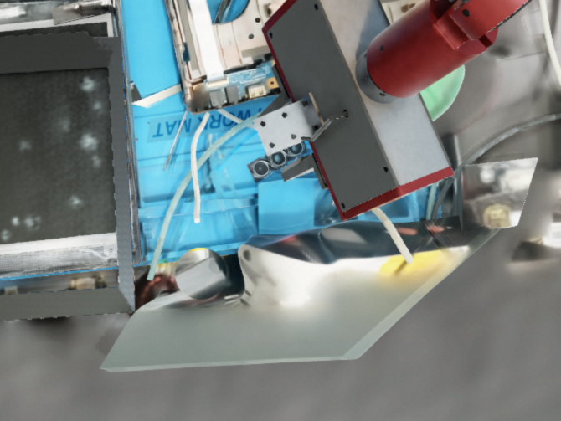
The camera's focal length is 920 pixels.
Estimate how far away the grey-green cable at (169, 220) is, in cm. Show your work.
Physical size ~ 9.3 cm
Opposite edges: (147, 279), (188, 172)
Size in pixels = sqrt((188 - 147)**2 + (279 - 172)**2) = 115 px
Distance from the camera = focal length * physical size / size in pixels = 920 * 9.3 / 115 = 74.4 cm
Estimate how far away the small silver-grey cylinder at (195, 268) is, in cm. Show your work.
Physical size ~ 4.2 cm
Opposite edges: (182, 255), (219, 292)
Size in pixels = sqrt((219 - 182)**2 + (292 - 255)**2) = 52 px
Distance from the camera = focal length * physical size / size in pixels = 920 * 4.2 / 52 = 74.3 cm
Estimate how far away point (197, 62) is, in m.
0.76
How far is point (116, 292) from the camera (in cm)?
75.2
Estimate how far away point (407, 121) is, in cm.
58.1
